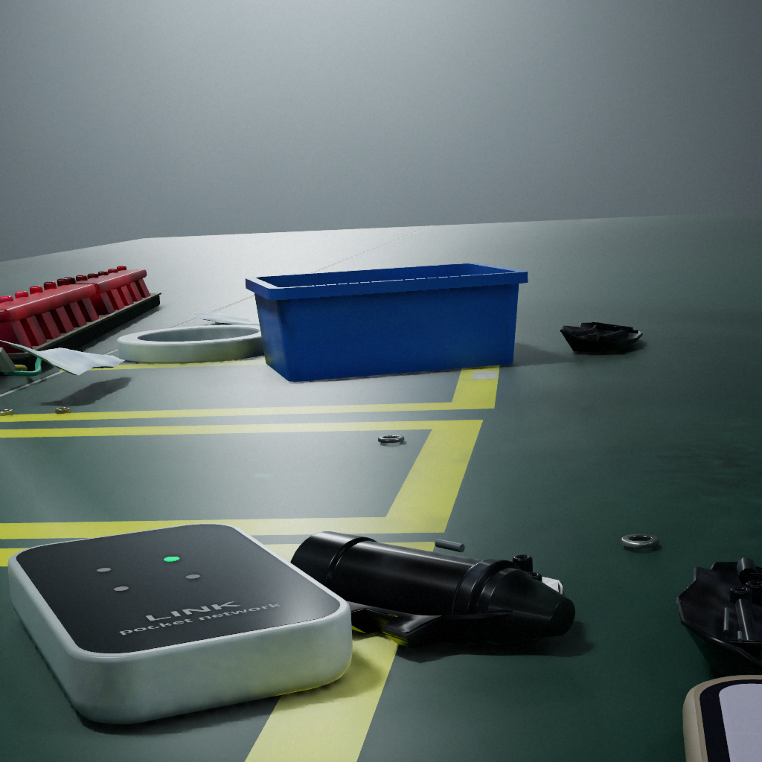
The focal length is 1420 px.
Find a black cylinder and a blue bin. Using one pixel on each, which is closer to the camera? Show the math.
Black cylinder: pixel (430, 590), depth: about 32.4 cm
Blue bin: pixel (472, 305), depth: about 76.3 cm
Depths: 32.4 < 76.3
Answer: black cylinder
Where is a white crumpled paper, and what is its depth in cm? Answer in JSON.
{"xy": [78, 364], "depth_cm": 73.4}
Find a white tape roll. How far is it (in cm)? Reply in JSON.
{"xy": [192, 349], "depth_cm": 84.7}
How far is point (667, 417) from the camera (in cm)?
59.6
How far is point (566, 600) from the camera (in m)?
0.31
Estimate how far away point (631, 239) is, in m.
1.98
